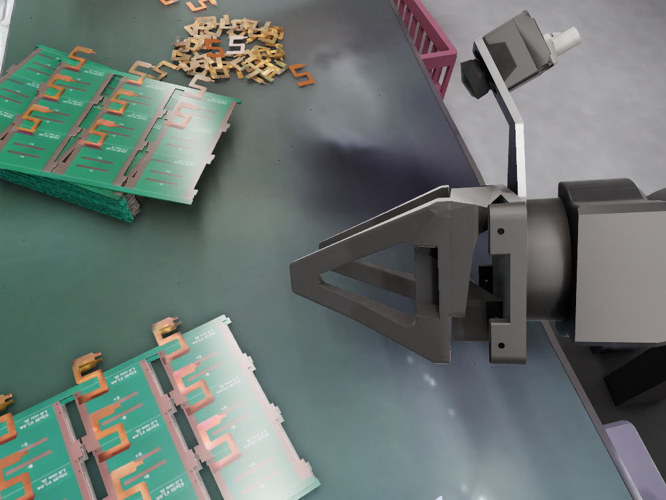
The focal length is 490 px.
spatial distance the spot at (267, 213) to the green circuit board panel seen at (60, 111) (mm):
171
closest to lens, the spot at (267, 213) or the spot at (501, 136):
spot at (267, 213)
the spot at (321, 126) depth (from camera) (mm):
420
